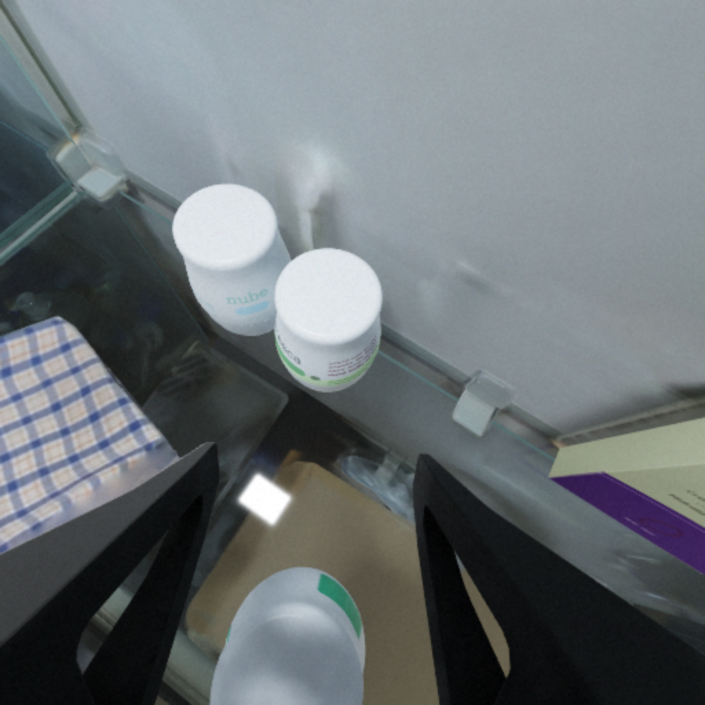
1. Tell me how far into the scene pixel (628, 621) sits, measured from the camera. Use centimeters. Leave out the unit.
5.4
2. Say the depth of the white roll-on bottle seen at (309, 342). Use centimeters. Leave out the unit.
16.4
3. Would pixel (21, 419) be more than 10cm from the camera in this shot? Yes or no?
Yes
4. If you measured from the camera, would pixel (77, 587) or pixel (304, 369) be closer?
pixel (77, 587)
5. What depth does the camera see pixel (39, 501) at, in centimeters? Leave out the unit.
20.1
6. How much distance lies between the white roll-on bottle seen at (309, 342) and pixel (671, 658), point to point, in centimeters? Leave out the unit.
13.5
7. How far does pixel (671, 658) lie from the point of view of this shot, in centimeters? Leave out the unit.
4.9
